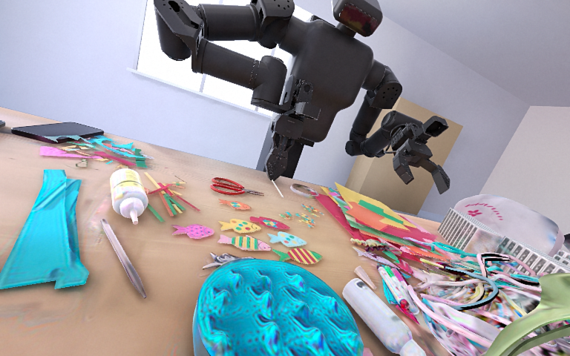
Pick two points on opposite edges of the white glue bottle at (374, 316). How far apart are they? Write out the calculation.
True size: about 3.0 cm
Opposite edges: (367, 324), (386, 305)
Size in pixels = sqrt((386 - 367)^2 + (324 - 305)^2) = 27 px
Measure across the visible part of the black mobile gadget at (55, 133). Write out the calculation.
True size: about 16.4 cm
Opposite edges: (23, 136), (100, 129)
Size in pixels = sqrt((100 - 23)^2 + (136 - 129)^2) = 77 px
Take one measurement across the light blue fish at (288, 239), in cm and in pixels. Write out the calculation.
True size: about 6.5 cm
Opposite edges: (268, 235), (305, 244)
Size in pixels = sqrt((305 - 268)^2 + (244 - 235)^2) = 38 px
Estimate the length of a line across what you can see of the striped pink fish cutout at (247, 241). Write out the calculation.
True size: about 7.4 cm
Opposite edges: (218, 239), (268, 244)
Size in pixels = sqrt((268 - 218)^2 + (244 - 239)^2) = 50 px
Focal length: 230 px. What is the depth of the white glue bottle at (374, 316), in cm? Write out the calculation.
Distance = focal length * true size / size in pixels = 230 * 3.0 / 27 = 25.6 cm
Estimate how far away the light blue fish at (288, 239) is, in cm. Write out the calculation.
Distance = focal length * true size / size in pixels = 230 * 6.5 / 38 = 39.3 cm
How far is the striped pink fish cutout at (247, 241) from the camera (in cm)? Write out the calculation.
Distance = focal length * true size / size in pixels = 230 * 7.4 / 50 = 34.0 cm
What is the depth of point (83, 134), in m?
0.505
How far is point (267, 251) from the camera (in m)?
0.329
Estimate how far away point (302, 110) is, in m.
0.530
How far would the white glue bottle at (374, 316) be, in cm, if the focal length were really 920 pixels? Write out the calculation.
Distance = focal length * true size / size in pixels = 920 * 3.0 / 27 = 102.2 cm
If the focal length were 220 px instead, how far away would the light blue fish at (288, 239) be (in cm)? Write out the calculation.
Distance = focal length * true size / size in pixels = 220 * 6.5 / 38 = 37.6 cm
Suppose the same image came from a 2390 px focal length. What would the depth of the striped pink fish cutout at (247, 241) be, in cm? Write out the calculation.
Distance = focal length * true size / size in pixels = 2390 * 7.4 / 50 = 353.7 cm
